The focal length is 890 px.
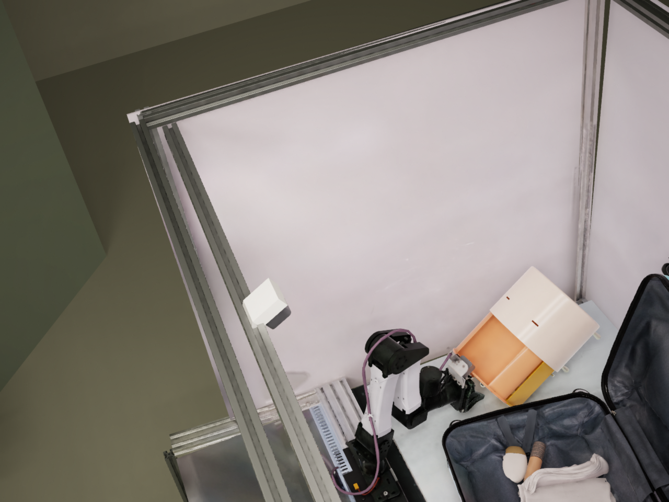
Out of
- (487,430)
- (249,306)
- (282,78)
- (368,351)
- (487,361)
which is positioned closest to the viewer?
(249,306)

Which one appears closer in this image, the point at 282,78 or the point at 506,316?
the point at 282,78

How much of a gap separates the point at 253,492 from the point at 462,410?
58.0 cm

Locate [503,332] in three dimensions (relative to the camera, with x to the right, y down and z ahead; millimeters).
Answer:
(448, 216, 2367)

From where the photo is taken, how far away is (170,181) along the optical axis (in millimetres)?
1888

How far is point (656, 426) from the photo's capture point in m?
2.095

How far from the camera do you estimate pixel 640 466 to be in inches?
80.27

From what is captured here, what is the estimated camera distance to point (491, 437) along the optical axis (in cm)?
222.7

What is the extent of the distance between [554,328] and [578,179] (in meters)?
0.401

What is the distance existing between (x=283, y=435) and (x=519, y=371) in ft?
2.124

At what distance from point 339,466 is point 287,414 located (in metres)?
1.123

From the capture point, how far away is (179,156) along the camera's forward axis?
1700 millimetres

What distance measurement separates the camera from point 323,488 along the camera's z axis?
44.59 inches

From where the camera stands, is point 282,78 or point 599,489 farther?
point 599,489

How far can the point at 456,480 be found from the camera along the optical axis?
2.077 metres

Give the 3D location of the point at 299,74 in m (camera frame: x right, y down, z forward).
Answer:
(-0.071, -0.362, 1.824)

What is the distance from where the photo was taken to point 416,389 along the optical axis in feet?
7.148
